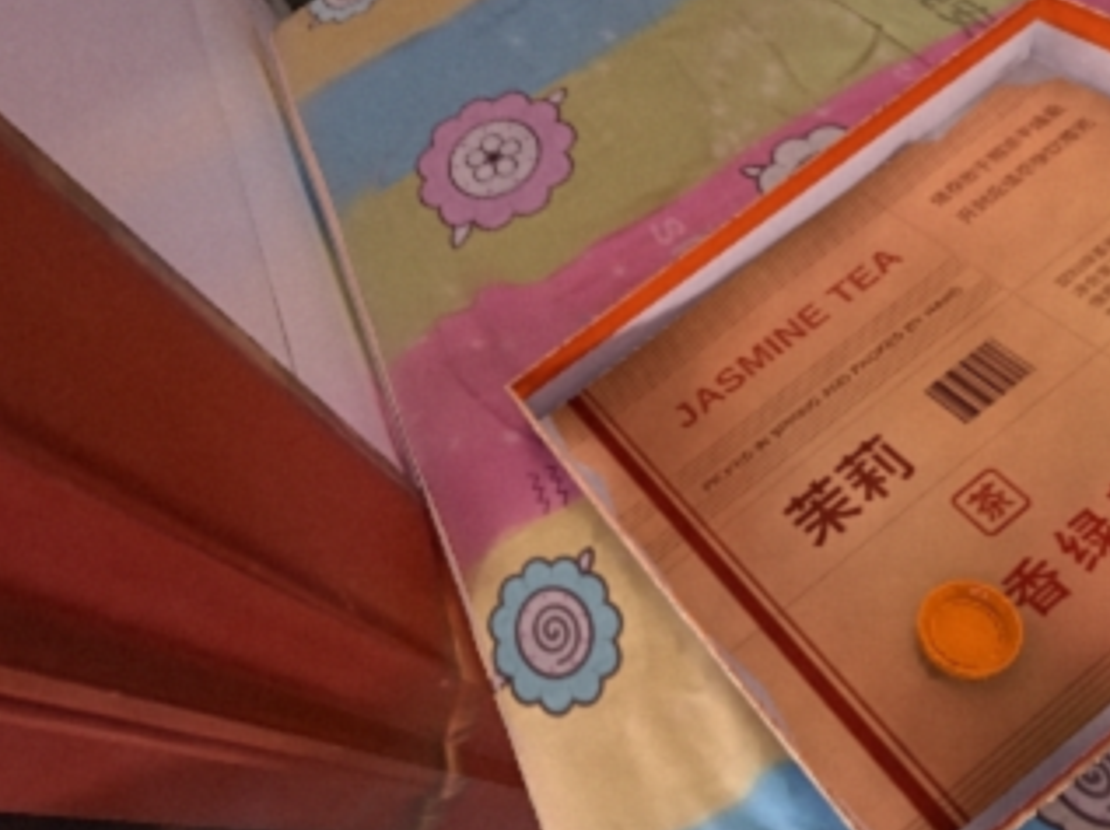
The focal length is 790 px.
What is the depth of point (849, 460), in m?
0.306
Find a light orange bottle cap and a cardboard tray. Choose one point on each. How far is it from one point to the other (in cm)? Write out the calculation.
Light orange bottle cap: at (971, 649), depth ≈ 26.2 cm
Cardboard tray: at (1006, 232), depth ≈ 33.5 cm
Offset across the image ≈ 16.6 cm
Depth offset = 33.5 - 26.2 = 7.3 cm
Distance = √(offset across the image² + depth offset²) = √(16.6² + 7.3²) = 18.1 cm
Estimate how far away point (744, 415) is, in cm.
32.8
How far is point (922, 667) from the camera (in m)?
0.266
